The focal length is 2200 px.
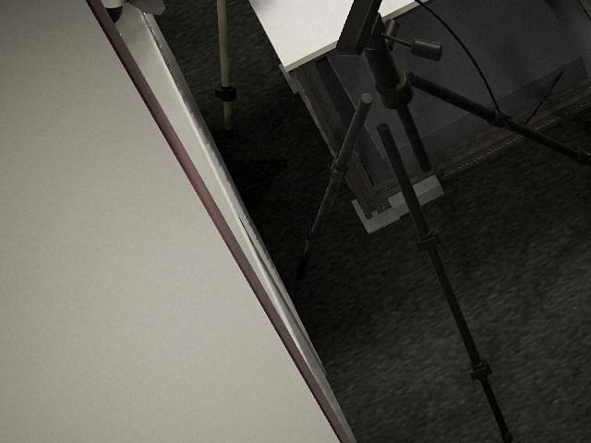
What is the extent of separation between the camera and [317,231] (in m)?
4.826

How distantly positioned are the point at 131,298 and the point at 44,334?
13.0 centimetres

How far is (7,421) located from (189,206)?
18.24 inches

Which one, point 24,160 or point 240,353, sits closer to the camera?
point 24,160

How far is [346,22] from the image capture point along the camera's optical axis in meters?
4.087

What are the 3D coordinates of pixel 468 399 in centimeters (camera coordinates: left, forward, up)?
(-37.7, 477.8, -38.7)

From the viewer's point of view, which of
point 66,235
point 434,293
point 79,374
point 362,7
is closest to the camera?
point 66,235

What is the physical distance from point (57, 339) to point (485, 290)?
1996mm

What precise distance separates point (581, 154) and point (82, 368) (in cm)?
192.2

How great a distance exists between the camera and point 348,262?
16.630ft

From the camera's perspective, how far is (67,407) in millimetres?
3202

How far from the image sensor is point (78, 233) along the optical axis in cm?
292.2

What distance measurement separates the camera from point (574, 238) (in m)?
4.928

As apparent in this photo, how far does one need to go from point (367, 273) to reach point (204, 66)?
0.808 meters

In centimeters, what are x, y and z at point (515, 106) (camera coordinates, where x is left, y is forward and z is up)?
(-50.2, 500.8, 26.2)

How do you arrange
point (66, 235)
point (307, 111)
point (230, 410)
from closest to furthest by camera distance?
point (66, 235) → point (230, 410) → point (307, 111)

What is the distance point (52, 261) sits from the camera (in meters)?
2.946

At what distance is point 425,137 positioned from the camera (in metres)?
4.972

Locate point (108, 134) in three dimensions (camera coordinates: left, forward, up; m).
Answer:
(0.239, 2.800, 0.111)

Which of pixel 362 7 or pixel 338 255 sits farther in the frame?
pixel 338 255

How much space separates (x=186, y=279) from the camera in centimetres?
307.9

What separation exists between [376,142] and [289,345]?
5.571ft

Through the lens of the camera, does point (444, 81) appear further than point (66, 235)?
Yes
